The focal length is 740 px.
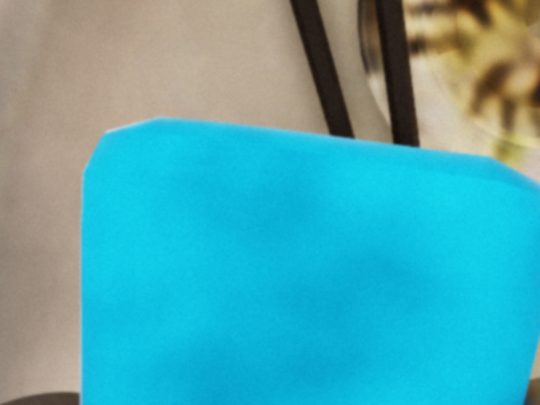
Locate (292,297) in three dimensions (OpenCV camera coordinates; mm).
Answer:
(3, 15, 115)

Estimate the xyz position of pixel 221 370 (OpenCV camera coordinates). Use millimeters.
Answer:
(-8, 26, 116)

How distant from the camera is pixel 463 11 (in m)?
0.226

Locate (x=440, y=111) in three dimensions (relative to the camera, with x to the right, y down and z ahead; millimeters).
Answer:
(51, -27, 219)

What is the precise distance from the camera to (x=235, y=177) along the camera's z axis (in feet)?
0.369

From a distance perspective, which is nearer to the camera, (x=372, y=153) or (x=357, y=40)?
(x=372, y=153)

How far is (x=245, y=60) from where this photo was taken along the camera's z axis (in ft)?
0.737

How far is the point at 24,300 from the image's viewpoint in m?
0.239

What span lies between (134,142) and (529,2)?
0.160m

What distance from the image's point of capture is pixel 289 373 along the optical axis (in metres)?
0.116

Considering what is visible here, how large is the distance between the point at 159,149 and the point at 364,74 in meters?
0.123

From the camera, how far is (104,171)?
0.113 metres

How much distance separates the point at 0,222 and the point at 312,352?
0.151 meters

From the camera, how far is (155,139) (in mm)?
112

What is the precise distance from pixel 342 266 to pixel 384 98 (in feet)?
0.376

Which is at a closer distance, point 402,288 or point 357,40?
point 402,288

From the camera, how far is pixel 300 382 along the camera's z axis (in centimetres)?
11.6

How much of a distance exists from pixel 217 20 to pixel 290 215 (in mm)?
126

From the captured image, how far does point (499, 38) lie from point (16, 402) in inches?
6.78

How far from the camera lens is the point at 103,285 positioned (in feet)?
0.378
